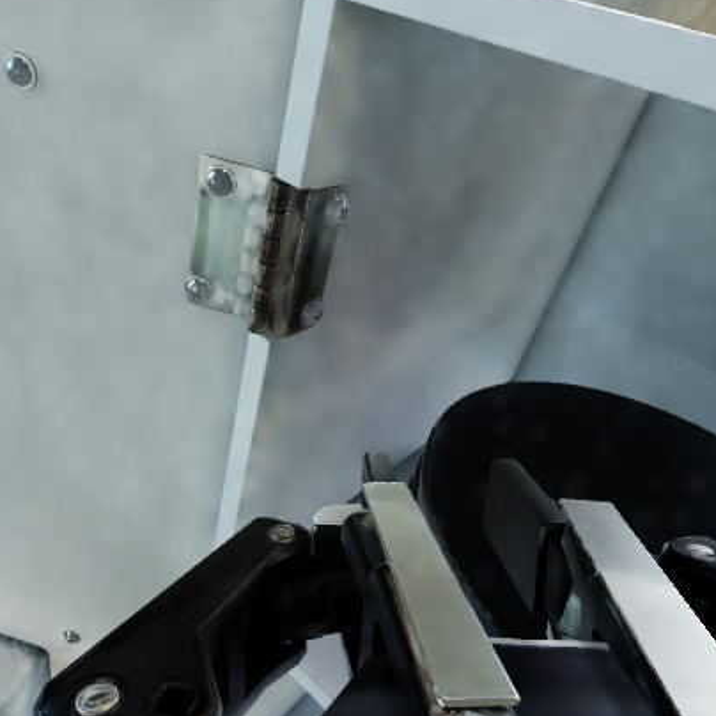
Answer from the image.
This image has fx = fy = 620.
Q1. Please report the distance between the lens and the spot at 357,38.
A1. Approximately 14.4 cm.

Q2. Please report the distance between the lens and the spot at 316,213.
A2. Approximately 16.3 cm.

Q3. Please report the distance between the lens and the spot at 564,681.
A3. Approximately 8.7 cm.

Q4. Please report the distance between the lens and the spot at 165,364.
A4. Approximately 19.9 cm.

Q5. Please report the distance between the lens and the spot at 514,679.
A5. Approximately 8.6 cm.

Q6. Please report the distance between the lens and the spot at 206,218.
A6. Approximately 17.0 cm.

Q7. Work out how far the spot at 66,155 is from the camera's viewpoint.
A7. Somewhere near 16.7 cm.

